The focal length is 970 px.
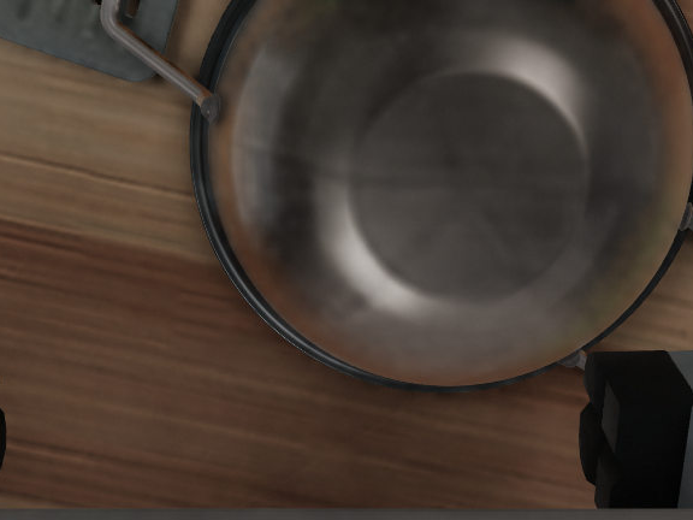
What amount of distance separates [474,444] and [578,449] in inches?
0.86

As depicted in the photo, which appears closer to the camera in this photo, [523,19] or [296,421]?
[523,19]

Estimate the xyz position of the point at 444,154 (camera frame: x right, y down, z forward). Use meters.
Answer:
(0.016, -0.017, 0.154)

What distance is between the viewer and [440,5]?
0.495ft

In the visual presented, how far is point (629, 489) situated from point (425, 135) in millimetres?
64

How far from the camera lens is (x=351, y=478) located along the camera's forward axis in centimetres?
20.6

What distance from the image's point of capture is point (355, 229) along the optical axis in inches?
6.22

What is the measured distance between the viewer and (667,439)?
112mm

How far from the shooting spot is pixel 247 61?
0.16 m

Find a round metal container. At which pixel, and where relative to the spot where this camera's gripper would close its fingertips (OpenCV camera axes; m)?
[381,170], offset (0.013, -0.033, 0.023)

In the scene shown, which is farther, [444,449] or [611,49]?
[444,449]

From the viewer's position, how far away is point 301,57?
0.16 metres

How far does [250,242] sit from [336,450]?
58mm

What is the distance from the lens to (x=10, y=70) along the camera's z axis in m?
0.18

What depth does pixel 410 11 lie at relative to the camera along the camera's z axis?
5.95 inches

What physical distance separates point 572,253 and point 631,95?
2.7 cm

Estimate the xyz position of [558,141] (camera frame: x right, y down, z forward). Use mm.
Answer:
(34, -19, 153)

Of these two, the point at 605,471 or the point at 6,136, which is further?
the point at 6,136
